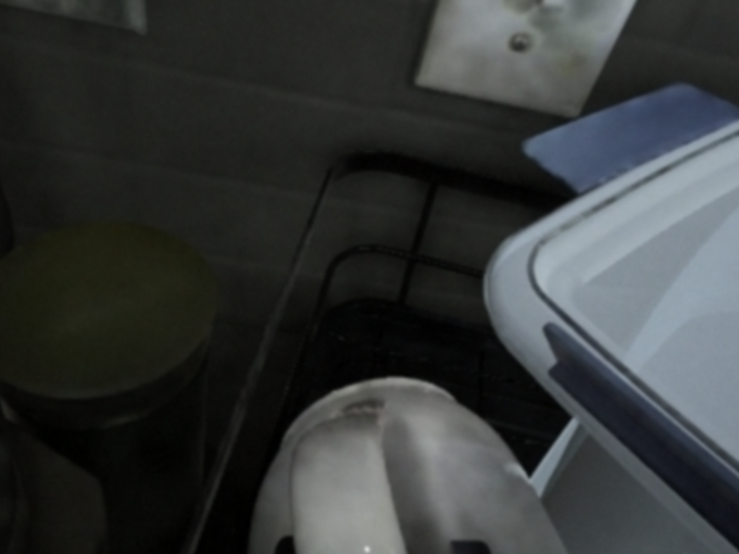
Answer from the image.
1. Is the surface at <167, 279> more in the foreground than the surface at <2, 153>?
yes
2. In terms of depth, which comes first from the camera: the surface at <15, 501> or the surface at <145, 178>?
the surface at <15, 501>
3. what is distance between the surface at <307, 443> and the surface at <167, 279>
71mm
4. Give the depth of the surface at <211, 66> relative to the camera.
225mm
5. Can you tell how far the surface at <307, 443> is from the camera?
120mm
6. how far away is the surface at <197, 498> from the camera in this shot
231mm
